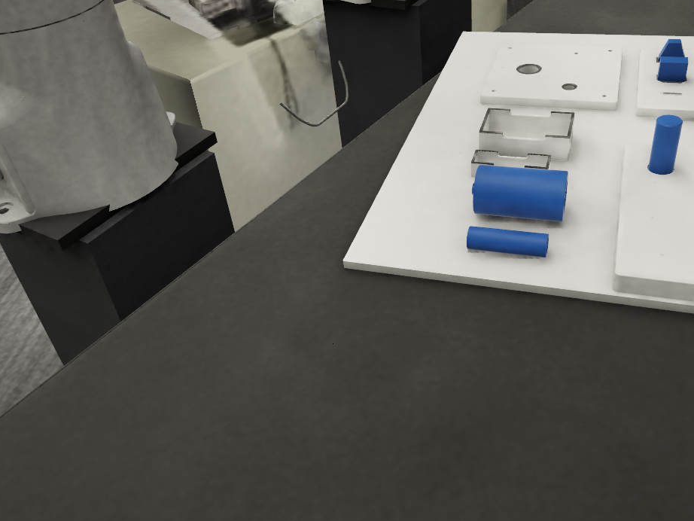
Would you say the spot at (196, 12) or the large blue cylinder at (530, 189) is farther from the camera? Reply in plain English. Of the spot at (196, 12) and the large blue cylinder at (530, 189), the more distant from the viewpoint is the spot at (196, 12).
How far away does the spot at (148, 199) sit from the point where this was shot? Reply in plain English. Relative to the camera, the spot at (148, 199) sits at a depth of 22.3 in.
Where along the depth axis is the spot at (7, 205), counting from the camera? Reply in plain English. From where the picture was taken, the spot at (7, 205) is about 22.1 in away.
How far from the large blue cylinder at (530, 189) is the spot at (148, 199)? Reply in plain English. A string stretched from the spot at (148, 199) to the large blue cylinder at (530, 189) would measure 11.6 in.
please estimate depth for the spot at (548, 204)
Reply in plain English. Along the camera's viewing axis, the spot at (548, 204) is 17.9 in out.
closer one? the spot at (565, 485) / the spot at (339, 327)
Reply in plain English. Of the two, the spot at (565, 485) and the spot at (339, 327), the one nearest the camera is the spot at (565, 485).
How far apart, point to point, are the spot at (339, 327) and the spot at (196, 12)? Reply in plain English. Measured in 3D, the distance from the spot at (339, 327) to the spot at (196, 12) is 47.6 in.
